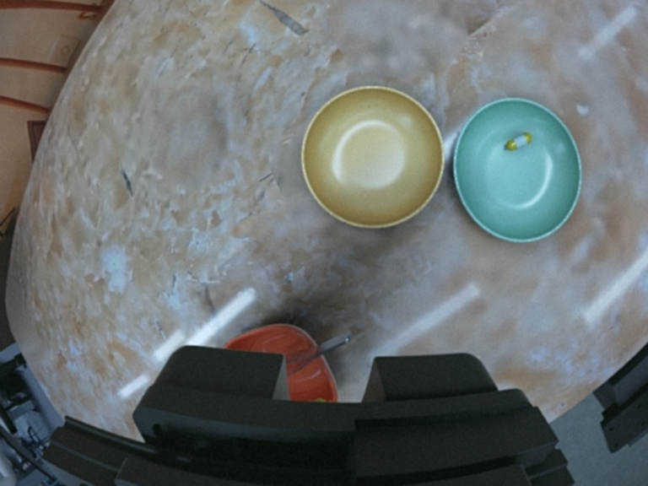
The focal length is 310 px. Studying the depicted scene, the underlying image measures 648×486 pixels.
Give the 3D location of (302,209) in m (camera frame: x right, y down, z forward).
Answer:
(-0.017, -0.026, 0.241)

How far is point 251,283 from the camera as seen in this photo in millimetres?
265

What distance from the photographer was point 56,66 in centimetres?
27.5

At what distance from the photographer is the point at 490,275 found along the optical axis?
21.2 centimetres

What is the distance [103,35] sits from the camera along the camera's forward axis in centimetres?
26.9

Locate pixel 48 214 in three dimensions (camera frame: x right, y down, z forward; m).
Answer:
(-0.424, -0.043, 0.348)

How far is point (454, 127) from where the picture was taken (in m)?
0.201

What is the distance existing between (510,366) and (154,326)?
362 millimetres

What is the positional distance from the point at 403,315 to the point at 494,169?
0.131m

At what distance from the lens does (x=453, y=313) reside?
8.83 inches

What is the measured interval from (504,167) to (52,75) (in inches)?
21.88

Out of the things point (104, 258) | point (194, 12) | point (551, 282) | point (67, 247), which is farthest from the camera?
point (67, 247)

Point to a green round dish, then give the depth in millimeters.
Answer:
[539,206], 189 millimeters

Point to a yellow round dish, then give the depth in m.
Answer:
(350, 143), 0.219 m

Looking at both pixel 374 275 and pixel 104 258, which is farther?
pixel 104 258

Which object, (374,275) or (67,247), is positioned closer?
(374,275)

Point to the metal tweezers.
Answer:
(314, 353)

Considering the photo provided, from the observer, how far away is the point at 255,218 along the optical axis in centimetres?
25.3

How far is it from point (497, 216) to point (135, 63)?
1.250 feet

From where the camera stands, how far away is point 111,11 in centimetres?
26.0
